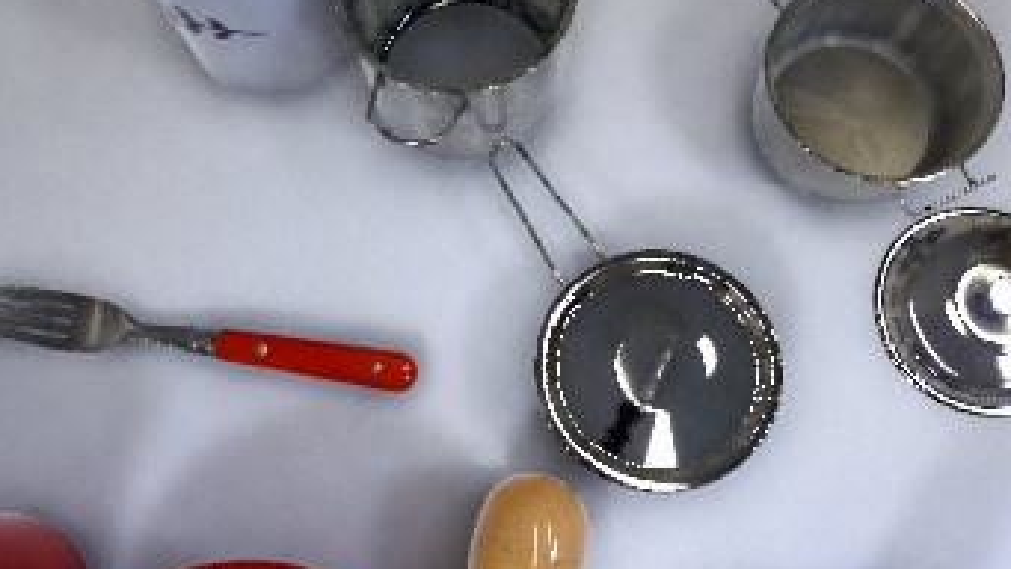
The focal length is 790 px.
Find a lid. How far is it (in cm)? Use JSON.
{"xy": [662, 351], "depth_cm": 31.8}
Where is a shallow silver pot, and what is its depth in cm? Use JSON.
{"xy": [876, 51], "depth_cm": 37.5}
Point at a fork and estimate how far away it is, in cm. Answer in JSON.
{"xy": [401, 368], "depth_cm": 33.4}
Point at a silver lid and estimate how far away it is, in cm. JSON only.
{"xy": [970, 285], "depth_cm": 34.0}
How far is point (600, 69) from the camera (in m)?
0.376
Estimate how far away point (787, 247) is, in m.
0.357
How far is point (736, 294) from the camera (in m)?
0.322
